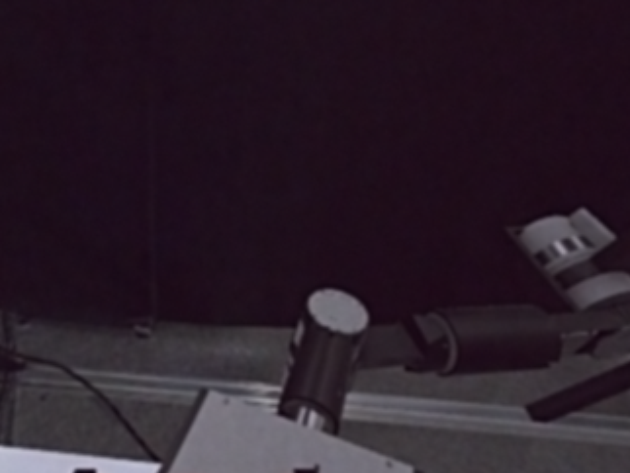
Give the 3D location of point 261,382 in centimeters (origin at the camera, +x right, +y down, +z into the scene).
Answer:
(-16.6, 40.4, 135.0)

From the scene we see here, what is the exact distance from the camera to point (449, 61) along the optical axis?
1176 millimetres

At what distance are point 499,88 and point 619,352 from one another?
2.498 ft

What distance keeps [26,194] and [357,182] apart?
87.7 centimetres

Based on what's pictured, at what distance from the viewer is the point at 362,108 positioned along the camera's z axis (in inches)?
46.29

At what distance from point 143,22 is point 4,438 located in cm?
104.7

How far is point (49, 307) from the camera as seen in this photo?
126.5 centimetres

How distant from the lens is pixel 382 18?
1.070m

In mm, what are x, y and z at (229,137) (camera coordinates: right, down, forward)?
(-221, -254, 1149)

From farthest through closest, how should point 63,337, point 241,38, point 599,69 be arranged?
point 63,337 → point 599,69 → point 241,38

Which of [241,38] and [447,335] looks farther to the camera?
[241,38]

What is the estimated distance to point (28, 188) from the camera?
42.01 inches

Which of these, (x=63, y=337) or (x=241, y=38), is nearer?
(x=241, y=38)

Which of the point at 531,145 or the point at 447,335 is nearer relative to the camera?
the point at 447,335

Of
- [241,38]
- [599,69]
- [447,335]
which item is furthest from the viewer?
[599,69]

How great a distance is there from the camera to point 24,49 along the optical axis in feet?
2.939

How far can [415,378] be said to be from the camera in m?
1.486

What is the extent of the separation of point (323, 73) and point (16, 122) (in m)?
0.762

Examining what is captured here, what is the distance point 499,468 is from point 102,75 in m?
1.320

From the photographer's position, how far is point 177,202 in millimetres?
1230

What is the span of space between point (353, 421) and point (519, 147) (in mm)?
815

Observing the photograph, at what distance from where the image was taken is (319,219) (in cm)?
134.8

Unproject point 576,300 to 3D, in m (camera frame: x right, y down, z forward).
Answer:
(0.262, 0.062, 0.588)
